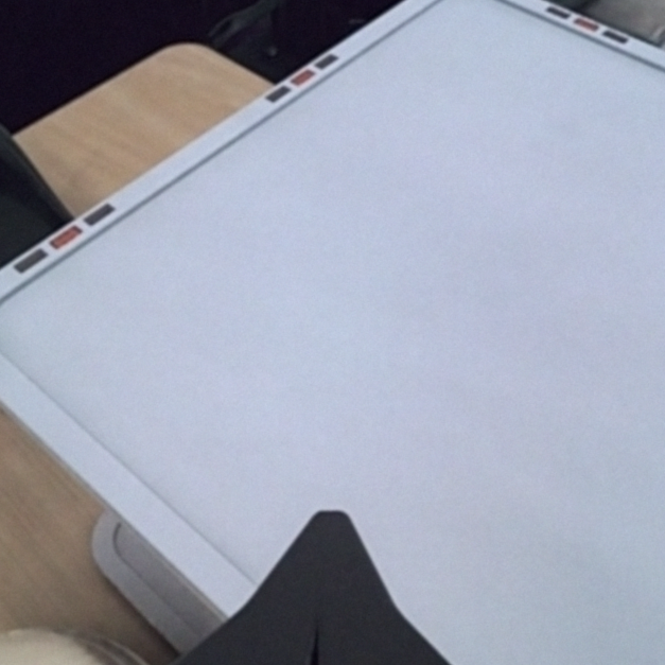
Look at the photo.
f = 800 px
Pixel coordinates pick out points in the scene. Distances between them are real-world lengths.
The distance of point 133,583 from point 486,30 is about 27.4 centimeters.
Out of point 395,104 and point 133,583, the one further from the camera is point 133,583.
The depth of point 517,250 is 24.8 centimeters.
The photo places point 486,30 at a depth of 31.9 centimeters.
The distance from point 395,104 to point 303,72 is 3.8 centimeters.
The distance separating point 642,58 and point 517,250 is roughly 11.5 centimeters.
The distance from the camera to point 642,58 is 30.4 centimeters.
